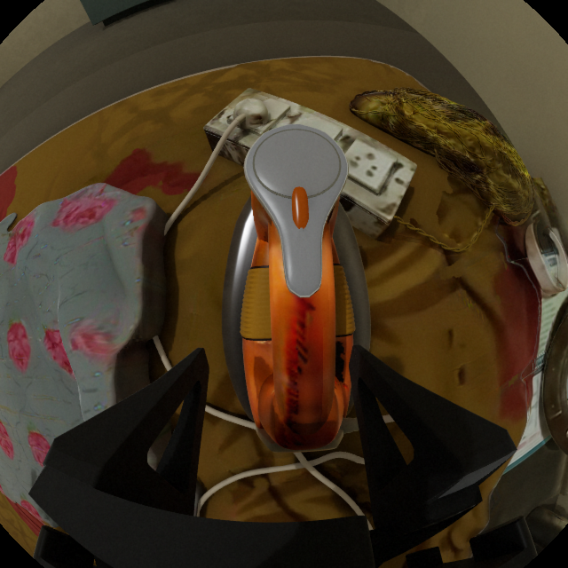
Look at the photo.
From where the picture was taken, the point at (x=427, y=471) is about 4 cm away.
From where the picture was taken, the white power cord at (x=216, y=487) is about 19 cm away.
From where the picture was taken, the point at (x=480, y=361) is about 21 cm away.
